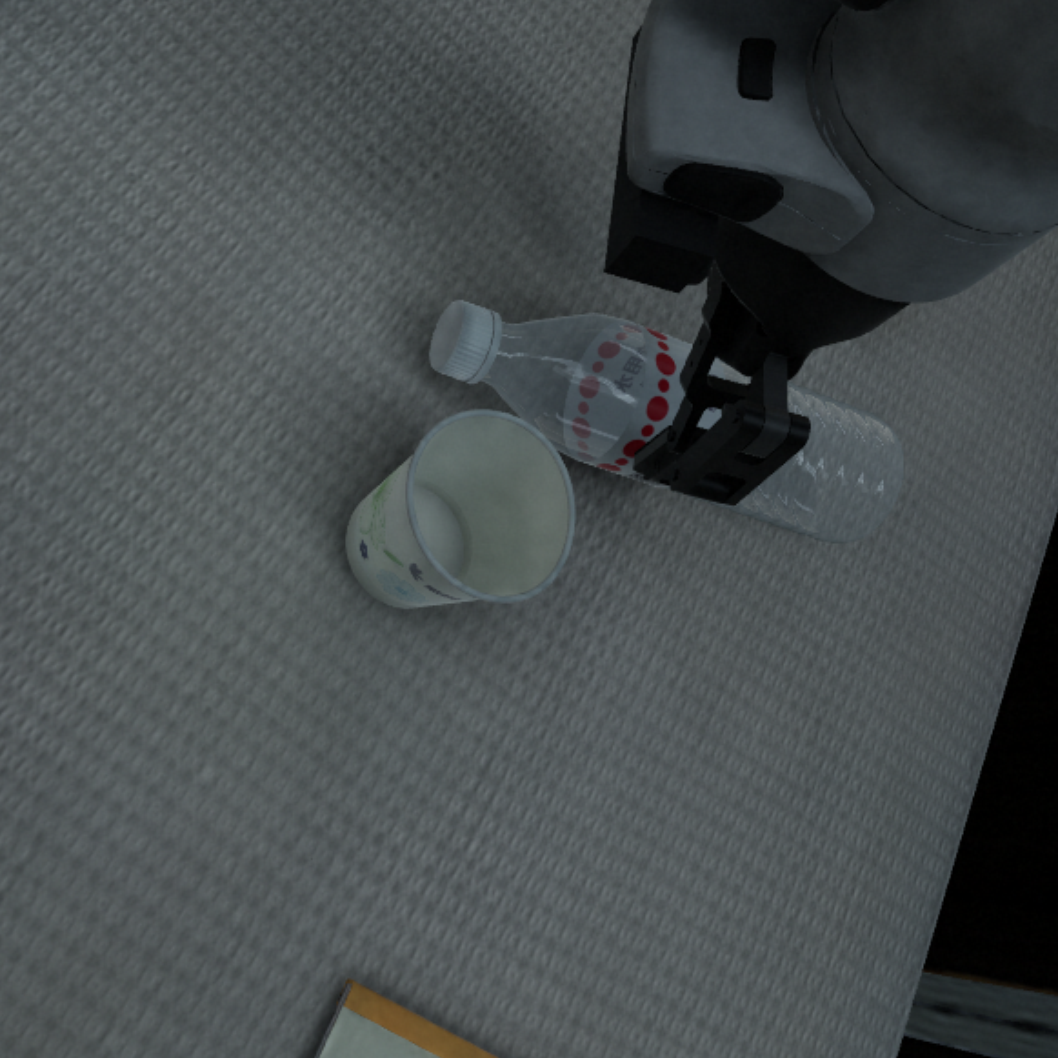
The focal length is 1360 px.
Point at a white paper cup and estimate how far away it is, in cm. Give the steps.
Pixel: (502, 480)
Edges: (454, 414), (464, 601)
Apparent size = √((464 − 454)² + (601 − 414)²) = 187 px
Actual size ≈ 6.8 cm
Distance from the camera = focal length × actual size / apparent size = 1360 × 6.8 / 187 = 49.5 cm
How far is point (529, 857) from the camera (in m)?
0.549
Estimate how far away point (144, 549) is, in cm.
51.6
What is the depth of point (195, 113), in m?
0.583
